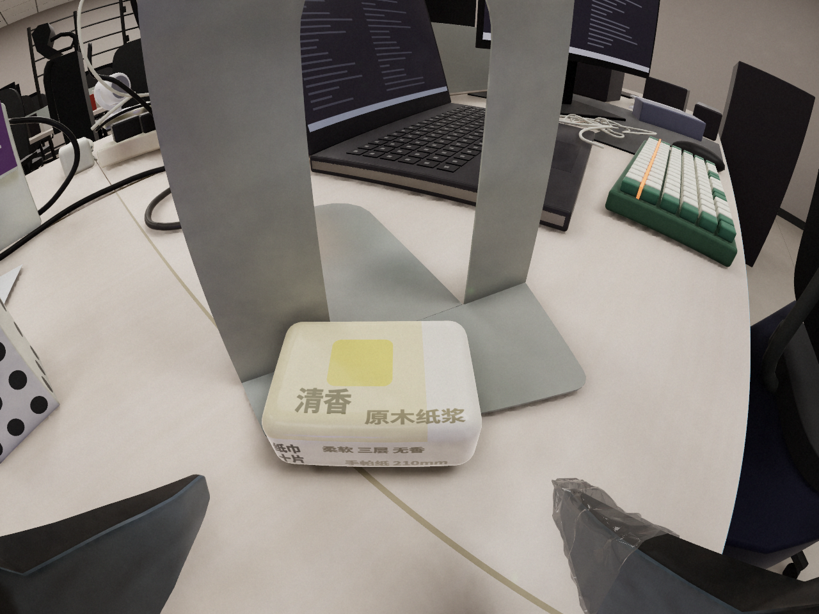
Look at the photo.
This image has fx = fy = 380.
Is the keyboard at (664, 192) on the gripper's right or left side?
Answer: right
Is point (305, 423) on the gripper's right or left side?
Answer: left
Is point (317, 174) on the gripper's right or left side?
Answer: left
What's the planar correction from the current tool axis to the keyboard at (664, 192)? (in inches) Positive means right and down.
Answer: [9, -5]
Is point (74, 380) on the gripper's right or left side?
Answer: left
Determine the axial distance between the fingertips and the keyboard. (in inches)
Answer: 8
